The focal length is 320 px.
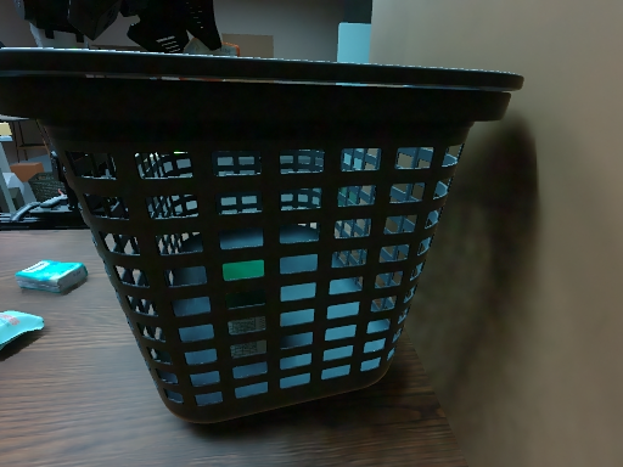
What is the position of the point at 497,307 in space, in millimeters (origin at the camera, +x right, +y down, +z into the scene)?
(137, 54, 235)

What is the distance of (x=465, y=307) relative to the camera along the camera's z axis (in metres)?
0.278

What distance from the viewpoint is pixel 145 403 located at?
0.298 m

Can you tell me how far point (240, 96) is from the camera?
13.6 cm

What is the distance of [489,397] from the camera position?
23.6cm

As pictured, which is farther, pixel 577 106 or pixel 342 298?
pixel 342 298

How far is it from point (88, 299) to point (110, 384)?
18.1cm

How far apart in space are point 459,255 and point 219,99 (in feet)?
0.818

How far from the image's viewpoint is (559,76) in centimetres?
18.4

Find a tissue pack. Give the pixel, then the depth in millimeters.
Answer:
[45,273], 460 millimeters

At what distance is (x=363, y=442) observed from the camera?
269 millimetres

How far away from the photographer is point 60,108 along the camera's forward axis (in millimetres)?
124

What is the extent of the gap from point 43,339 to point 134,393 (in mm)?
159

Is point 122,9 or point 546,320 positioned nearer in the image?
point 546,320

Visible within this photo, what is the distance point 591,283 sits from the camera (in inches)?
6.25

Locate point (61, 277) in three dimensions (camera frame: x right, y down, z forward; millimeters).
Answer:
(-355, 63, 453)

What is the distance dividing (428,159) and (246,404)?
0.251 meters

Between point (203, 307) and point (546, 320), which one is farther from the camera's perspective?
point (203, 307)
